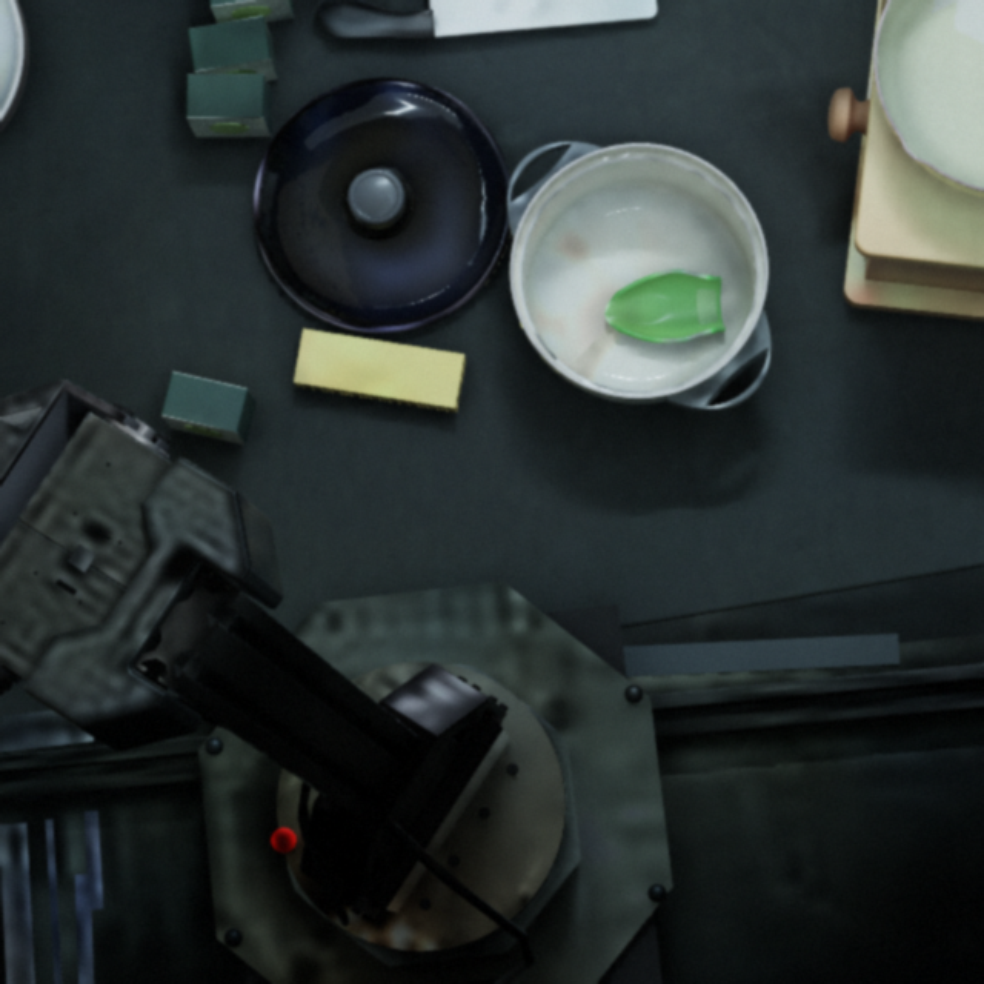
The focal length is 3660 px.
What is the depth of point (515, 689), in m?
1.64
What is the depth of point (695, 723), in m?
1.65
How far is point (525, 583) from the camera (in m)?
1.68
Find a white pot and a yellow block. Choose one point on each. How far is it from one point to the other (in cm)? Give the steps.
White pot: pixel (671, 219), depth ≈ 170.1 cm
Yellow block: pixel (326, 359), depth ≈ 169.0 cm
Difference in the image plane ≈ 17.3 cm
Depth difference = 170.1 - 169.0 = 1.1 cm
Straight-line distance = √(difference in the image plane² + depth difference²) = √(17.3² + 1.1²) = 17.3 cm
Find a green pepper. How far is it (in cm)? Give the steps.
Position in the image: (671, 303)
Edge pixels: (606, 310), (720, 303)
Size in the image = √((720 - 606)² + (310 - 303)²) = 114 px
Real size ≈ 5.3 cm
Depth = focal length · real size / size in the image = 3660 · 5.3 / 114 = 170.2 cm
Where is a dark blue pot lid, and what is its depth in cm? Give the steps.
Position in the image: (355, 180)
Edge pixels: (382, 76), (382, 333)
Size in the image = 333 - 76 = 257 px
Real size ≈ 12.1 cm
Depth = focal length · real size / size in the image = 3660 · 12.1 / 257 = 172.3 cm
